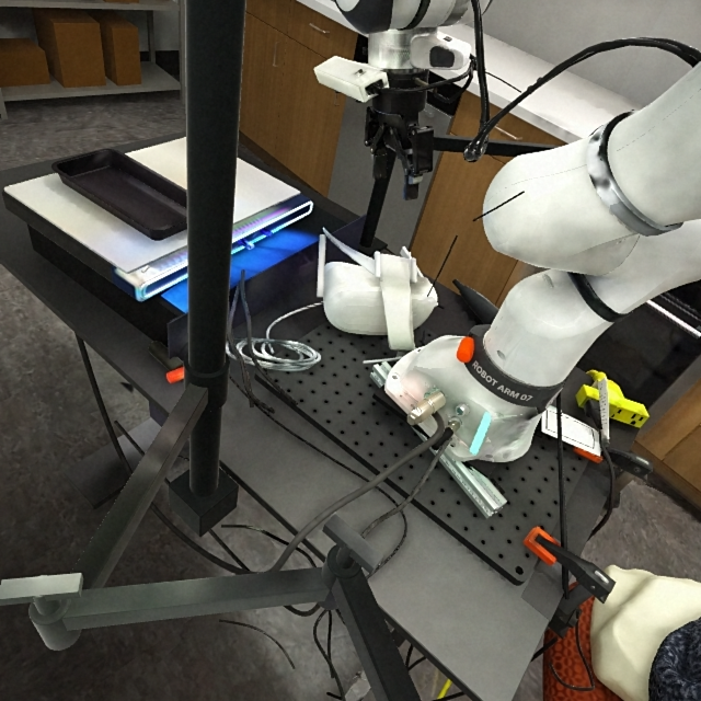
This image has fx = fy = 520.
the black tray @ [146, 187] depth estimate (cm): 85.1
further back: pixel [656, 378] or pixel [267, 458]: pixel [656, 378]
measured depth of the white vr headset @ [360, 307] (cm): 82.9
